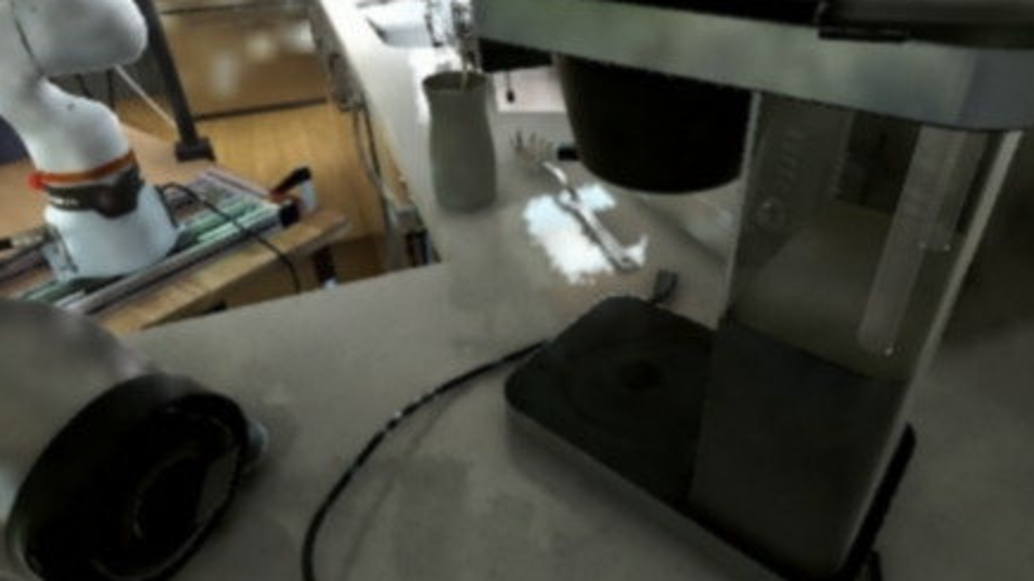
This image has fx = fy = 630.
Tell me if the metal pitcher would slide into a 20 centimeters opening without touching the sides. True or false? true
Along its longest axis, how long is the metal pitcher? It measures roughly 17.8 centimeters.
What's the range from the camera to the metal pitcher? It's 76.1 centimeters away.
